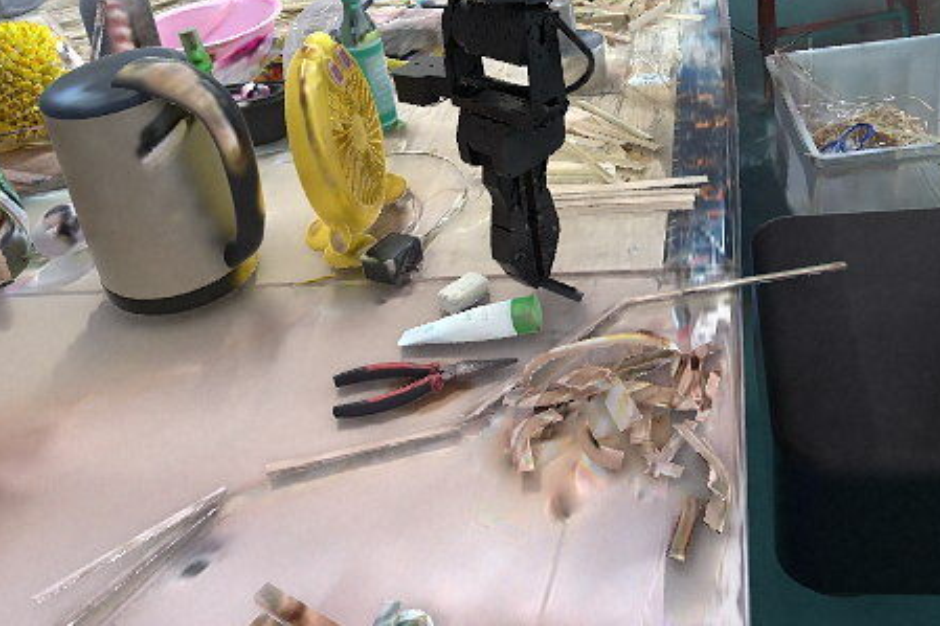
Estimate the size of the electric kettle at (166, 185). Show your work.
True size ≈ 26.2 cm
Opposite edges: (120, 52), (208, 303)
Size in the image = √((208 − 120)² + (303 − 52)²) = 266 px
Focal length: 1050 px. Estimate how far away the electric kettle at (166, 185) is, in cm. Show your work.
Distance from the camera = focal length × true size ÷ size in the image = 1050 × 26.2 ÷ 266 = 103.4 cm
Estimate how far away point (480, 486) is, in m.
0.79
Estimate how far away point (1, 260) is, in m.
1.09
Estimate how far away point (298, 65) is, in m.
1.02
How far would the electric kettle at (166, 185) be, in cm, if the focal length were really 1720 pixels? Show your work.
Distance from the camera = focal length × true size ÷ size in the image = 1720 × 26.2 ÷ 266 = 169.4 cm
